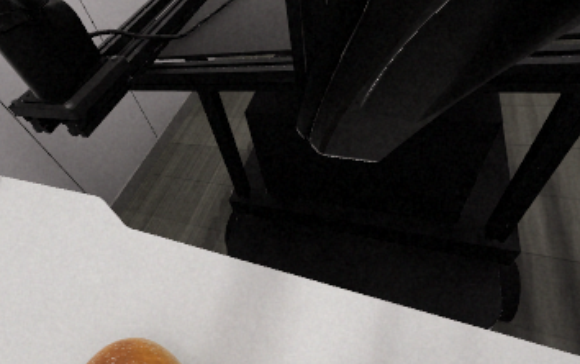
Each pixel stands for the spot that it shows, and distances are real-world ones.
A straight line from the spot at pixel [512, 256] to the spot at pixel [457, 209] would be 13.1 cm long.
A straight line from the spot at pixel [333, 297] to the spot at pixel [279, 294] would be 2.9 cm long.
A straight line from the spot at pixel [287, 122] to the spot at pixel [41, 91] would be 43.4 cm long.
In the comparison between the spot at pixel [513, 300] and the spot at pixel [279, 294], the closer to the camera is the spot at pixel [279, 294].
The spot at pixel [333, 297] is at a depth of 18.5 cm.
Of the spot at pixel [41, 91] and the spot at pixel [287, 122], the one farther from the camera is the spot at pixel [287, 122].
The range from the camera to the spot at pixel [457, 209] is 73.8 cm.
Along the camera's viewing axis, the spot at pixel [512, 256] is 74.9 cm out.
